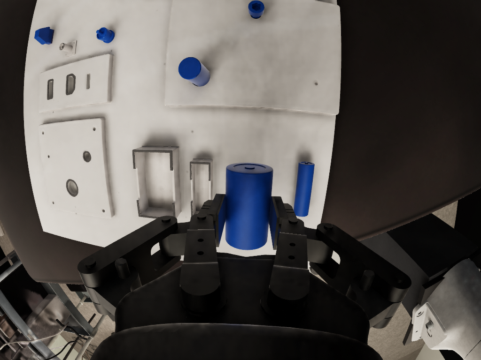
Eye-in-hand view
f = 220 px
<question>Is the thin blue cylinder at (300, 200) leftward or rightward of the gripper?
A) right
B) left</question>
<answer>A</answer>
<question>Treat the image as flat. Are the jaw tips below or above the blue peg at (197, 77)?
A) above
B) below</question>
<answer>B</answer>
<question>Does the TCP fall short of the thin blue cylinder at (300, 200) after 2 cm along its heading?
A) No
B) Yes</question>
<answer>B</answer>
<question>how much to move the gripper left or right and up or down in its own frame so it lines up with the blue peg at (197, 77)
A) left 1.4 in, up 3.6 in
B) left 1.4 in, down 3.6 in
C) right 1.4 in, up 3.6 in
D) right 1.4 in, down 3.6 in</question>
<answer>A</answer>
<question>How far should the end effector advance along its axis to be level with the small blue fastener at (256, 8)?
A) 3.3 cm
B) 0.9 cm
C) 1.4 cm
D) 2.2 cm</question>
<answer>A</answer>
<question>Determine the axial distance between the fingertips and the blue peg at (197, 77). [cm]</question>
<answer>0.9 cm.</answer>
